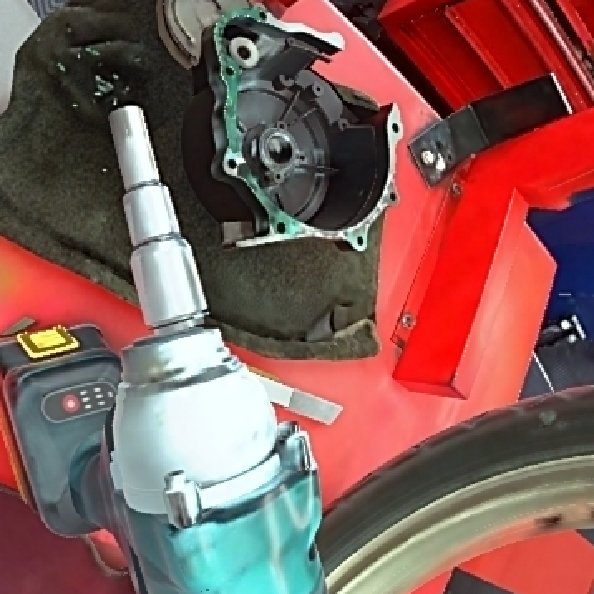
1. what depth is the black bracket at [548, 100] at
0.581 meters
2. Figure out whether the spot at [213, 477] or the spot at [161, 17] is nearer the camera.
The spot at [213, 477]
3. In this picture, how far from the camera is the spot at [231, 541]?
0.157 meters
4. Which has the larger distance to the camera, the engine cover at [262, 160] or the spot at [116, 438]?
The engine cover at [262, 160]
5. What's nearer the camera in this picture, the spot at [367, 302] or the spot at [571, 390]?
The spot at [571, 390]
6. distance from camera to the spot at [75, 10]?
0.378 meters
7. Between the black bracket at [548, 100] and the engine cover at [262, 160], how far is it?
0.344 meters
